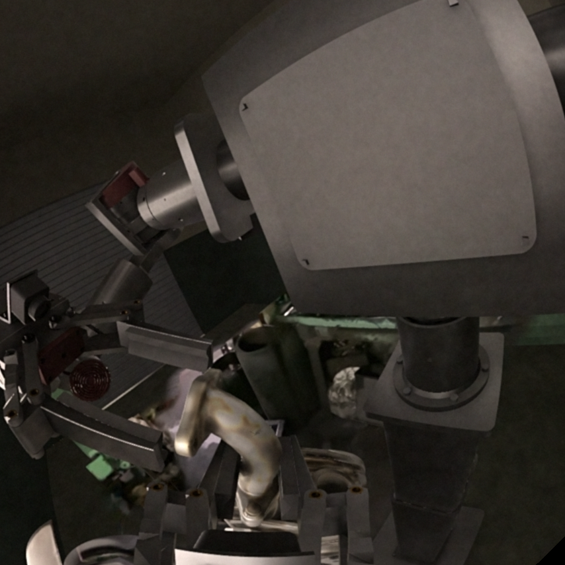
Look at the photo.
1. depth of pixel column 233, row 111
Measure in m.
0.222 m.
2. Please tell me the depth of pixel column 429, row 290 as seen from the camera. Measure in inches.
7.9 in.
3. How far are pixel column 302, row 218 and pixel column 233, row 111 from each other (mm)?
121 mm.
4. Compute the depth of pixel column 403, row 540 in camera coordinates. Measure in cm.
54.6 cm.
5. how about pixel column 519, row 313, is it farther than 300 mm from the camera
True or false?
False.
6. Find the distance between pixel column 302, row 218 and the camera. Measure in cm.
23.7 cm.
